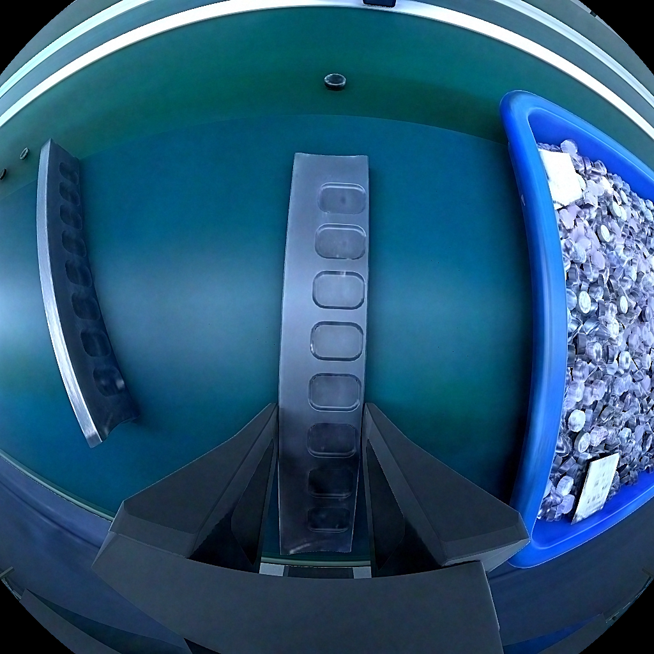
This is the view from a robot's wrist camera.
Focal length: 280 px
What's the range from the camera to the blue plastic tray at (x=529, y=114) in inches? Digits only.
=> 3.8
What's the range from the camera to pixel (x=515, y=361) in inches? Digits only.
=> 4.7
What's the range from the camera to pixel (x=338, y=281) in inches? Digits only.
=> 4.4
